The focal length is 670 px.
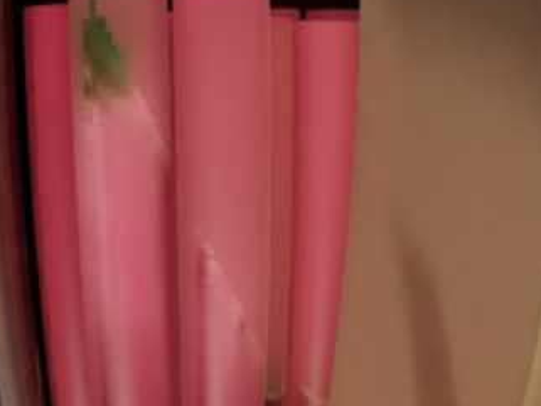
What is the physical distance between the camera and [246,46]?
8.72 inches

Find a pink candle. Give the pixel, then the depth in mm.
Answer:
(140,172), 222 mm

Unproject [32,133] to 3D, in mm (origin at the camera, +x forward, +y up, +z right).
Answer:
(242, 26, -91)

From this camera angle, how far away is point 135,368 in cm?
23.8

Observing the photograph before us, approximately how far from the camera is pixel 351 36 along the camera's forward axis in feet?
0.86

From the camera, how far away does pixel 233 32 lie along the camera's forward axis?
0.22m

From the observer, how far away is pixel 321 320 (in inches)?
11.45

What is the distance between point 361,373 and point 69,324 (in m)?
0.12

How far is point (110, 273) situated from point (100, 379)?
1.80 inches

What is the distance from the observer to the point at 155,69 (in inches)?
8.58

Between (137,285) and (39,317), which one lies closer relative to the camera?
(137,285)

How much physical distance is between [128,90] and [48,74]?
0.136 feet

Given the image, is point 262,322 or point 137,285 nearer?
point 137,285

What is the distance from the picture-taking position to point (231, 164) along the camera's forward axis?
229 mm

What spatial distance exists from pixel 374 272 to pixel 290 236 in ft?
0.18

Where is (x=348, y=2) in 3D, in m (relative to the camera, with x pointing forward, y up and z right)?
(0.356, 0.110, 0.045)

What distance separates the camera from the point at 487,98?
18.2cm
